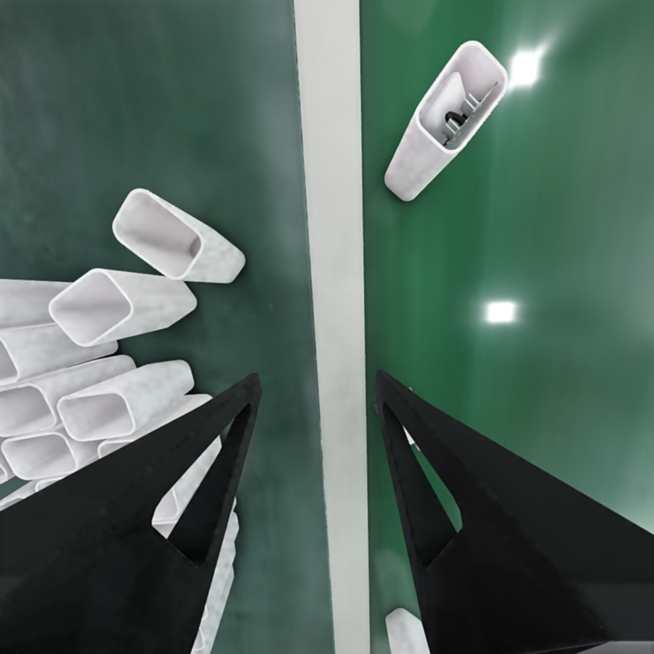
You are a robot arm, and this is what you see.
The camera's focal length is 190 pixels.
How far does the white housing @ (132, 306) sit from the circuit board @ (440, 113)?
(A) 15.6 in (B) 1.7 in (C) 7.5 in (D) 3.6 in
C
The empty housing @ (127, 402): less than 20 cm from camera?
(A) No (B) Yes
B
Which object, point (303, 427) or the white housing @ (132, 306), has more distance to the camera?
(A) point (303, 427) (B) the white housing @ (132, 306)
A
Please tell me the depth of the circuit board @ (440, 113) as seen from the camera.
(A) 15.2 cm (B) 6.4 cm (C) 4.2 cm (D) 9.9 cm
D
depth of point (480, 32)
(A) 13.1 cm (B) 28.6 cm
A
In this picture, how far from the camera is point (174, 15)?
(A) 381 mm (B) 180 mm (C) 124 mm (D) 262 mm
C
